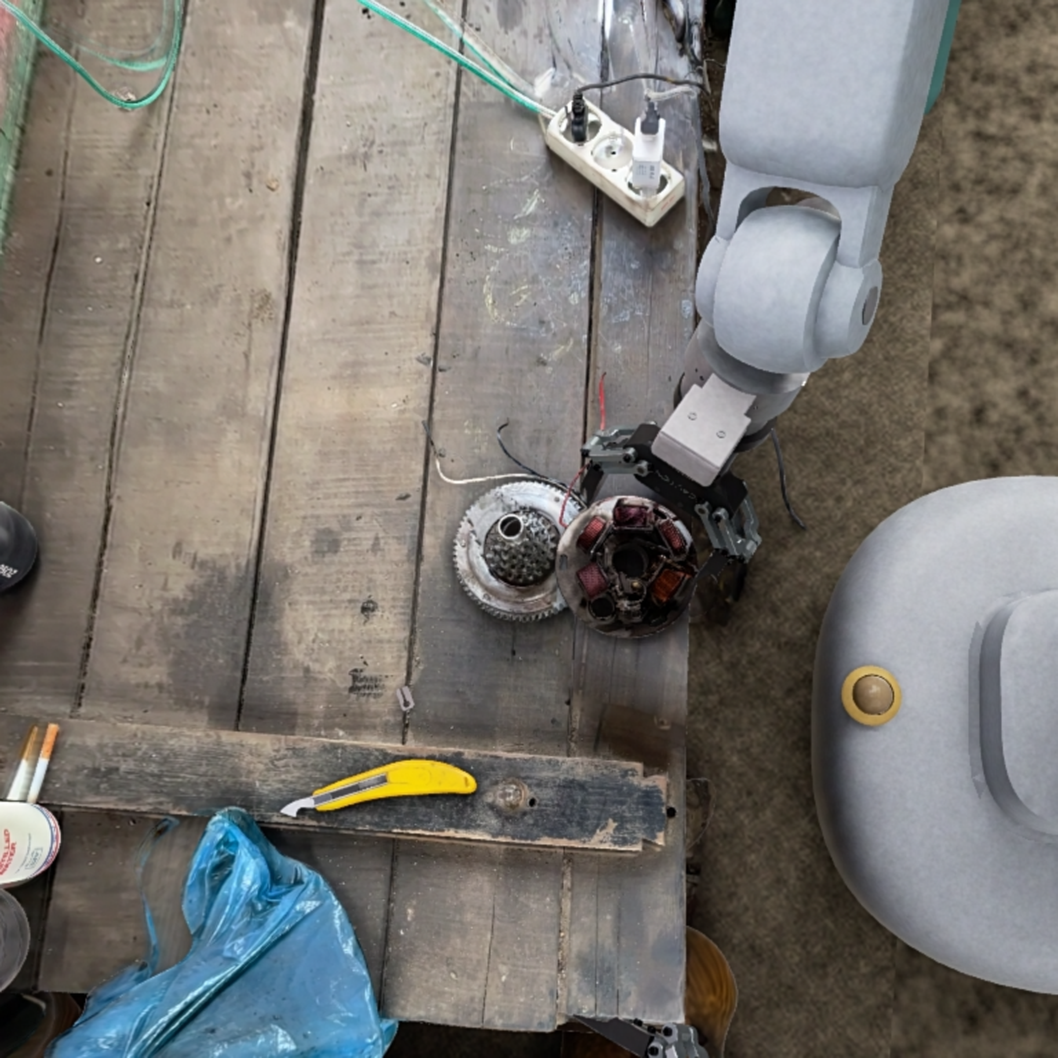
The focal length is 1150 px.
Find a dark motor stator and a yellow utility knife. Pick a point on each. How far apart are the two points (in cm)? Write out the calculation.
Dark motor stator: pixel (678, 566), depth ≈ 92.9 cm
Yellow utility knife: pixel (394, 773), depth ≈ 91.4 cm
Gap across the image ≈ 28.1 cm
Depth gap = 92.9 - 91.4 = 1.5 cm
Straight-line distance = √(gap across the image² + depth gap²) = √(28.1² + 1.5²) = 28.1 cm
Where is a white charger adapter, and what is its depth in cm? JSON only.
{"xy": [642, 168], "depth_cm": 98.9}
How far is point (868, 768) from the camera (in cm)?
121.9
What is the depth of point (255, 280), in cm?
108.0
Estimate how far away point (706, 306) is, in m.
0.667
